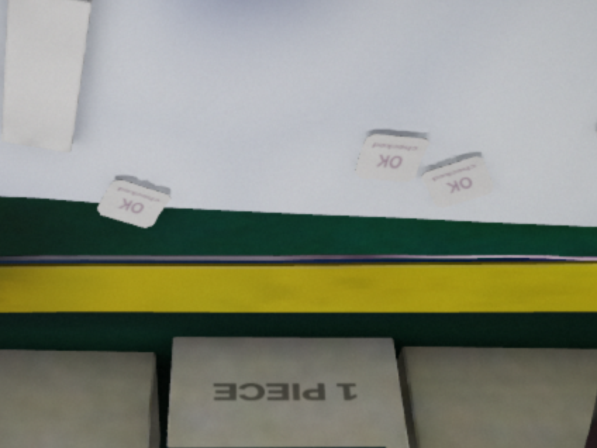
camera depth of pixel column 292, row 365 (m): 0.352
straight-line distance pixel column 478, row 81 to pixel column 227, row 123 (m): 0.077
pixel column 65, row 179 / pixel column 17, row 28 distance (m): 0.066
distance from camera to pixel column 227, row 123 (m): 0.244
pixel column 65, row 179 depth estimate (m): 0.261
